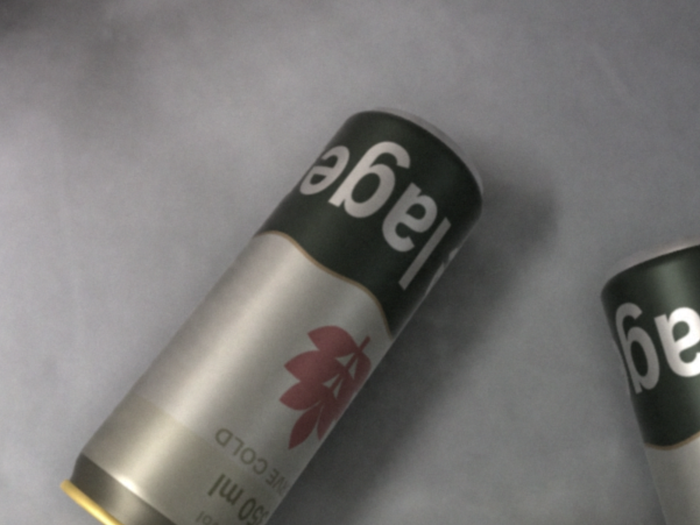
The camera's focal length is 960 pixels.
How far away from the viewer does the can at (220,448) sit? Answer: It's 266 mm away.
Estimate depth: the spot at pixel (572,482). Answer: 328 mm or so.
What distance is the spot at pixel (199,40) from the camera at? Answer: The camera is 368 mm from the spot at pixel (199,40).
